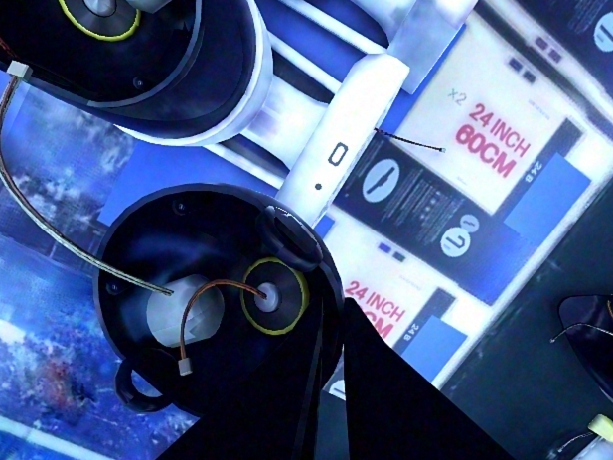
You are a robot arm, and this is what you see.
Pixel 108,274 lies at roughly 12.6 cm from the camera.
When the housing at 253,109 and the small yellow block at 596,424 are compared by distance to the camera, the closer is the housing.
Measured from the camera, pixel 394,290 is 32.8 cm away.
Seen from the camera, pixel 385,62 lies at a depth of 14.5 cm.
